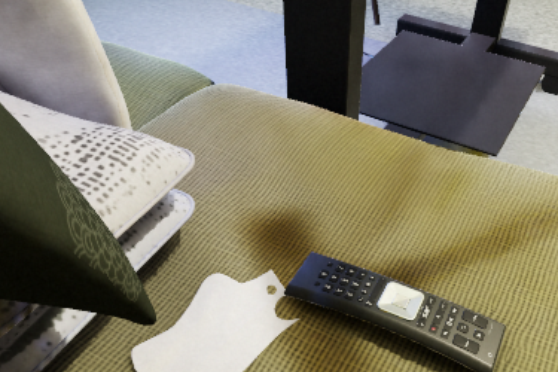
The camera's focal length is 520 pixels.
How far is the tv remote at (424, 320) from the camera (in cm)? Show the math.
True size: about 19.1 cm
Endpoints: (299, 269), (498, 351)
Size in the image = sqrt((498 - 299)^2 + (351 - 269)^2) = 215 px
Distance = focal length * true size / size in the image = 520 * 19.1 / 215 = 46.2 cm
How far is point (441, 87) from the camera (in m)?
1.340
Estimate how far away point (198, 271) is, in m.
0.508
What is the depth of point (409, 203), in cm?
58.1
